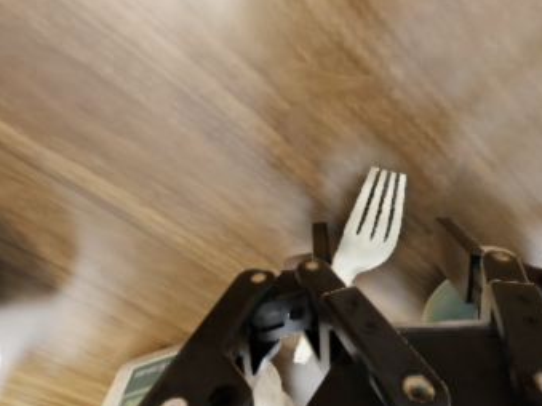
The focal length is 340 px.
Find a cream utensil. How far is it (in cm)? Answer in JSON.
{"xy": [370, 254], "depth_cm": 16.5}
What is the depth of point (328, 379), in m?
0.078
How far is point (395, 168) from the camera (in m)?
0.159
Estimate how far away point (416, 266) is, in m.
0.189
